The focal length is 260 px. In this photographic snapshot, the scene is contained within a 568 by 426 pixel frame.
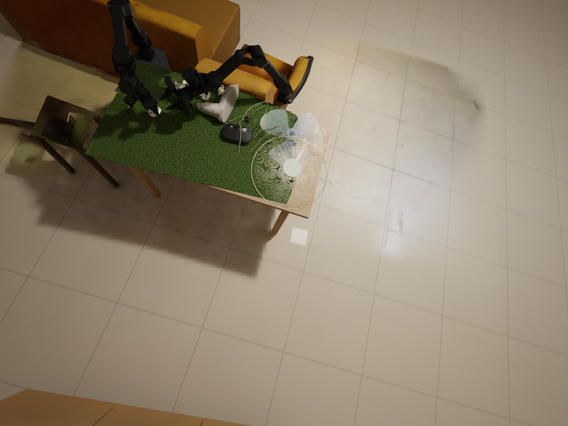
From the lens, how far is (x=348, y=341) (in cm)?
190.0

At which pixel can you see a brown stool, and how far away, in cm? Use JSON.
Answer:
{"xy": [53, 112], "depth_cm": 157.7}

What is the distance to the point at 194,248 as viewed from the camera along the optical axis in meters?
1.92

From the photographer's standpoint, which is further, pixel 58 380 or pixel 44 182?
pixel 44 182

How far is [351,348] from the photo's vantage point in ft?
6.20

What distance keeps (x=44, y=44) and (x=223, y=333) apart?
104.62 inches

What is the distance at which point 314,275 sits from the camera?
2001 mm

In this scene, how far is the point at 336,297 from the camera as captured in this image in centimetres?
198.0

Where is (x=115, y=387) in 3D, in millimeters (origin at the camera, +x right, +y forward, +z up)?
(-1021, 1602, -1055)

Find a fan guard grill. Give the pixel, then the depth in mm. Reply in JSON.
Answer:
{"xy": [290, 166], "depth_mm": 1366}

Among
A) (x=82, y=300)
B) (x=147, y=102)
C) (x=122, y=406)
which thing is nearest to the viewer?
(x=147, y=102)

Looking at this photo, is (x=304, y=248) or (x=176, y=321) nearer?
(x=176, y=321)

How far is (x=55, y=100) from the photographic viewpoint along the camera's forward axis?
1.60 m

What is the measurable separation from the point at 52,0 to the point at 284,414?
3081mm

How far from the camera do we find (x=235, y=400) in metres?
1.68

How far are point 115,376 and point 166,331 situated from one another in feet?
1.19

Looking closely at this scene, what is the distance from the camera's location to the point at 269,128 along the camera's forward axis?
1.42m

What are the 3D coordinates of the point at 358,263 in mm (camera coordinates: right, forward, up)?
(588, 2087, -400)

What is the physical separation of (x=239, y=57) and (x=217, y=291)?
1.44 m
